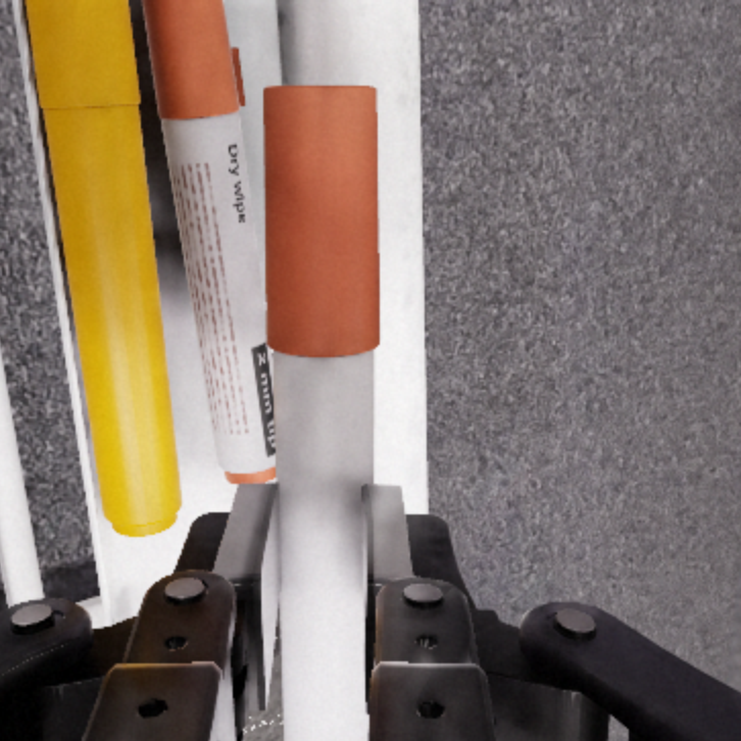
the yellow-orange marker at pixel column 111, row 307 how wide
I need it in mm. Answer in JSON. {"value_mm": 19}
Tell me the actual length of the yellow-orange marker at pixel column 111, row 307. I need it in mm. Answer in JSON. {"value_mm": 99}
